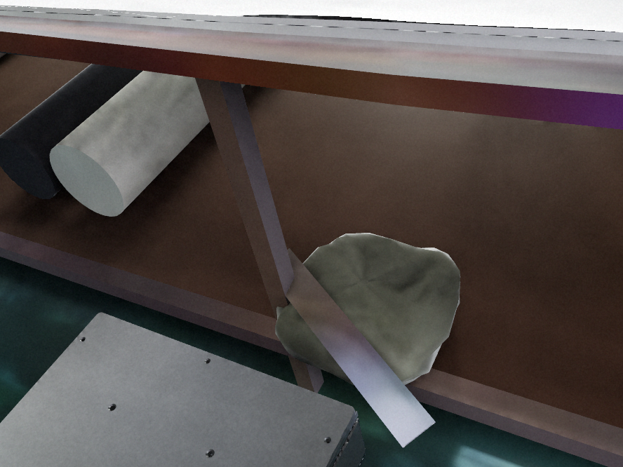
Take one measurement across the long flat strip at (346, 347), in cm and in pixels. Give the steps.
True size ~ 6.1 cm
Edge pixels: (334, 358), (362, 335)
Size in the image = sqrt((362 - 334)**2 + (358 - 335)**2) = 36 px
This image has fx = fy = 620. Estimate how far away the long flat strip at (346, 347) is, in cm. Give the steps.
Depth = focal length * true size / size in the image = 620 * 6.1 / 36 = 105.1 cm
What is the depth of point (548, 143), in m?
1.462
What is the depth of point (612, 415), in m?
0.975
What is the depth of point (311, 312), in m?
1.072
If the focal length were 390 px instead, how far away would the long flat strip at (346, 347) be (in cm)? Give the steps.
Depth = focal length * true size / size in the image = 390 * 6.1 / 36 = 66.1 cm
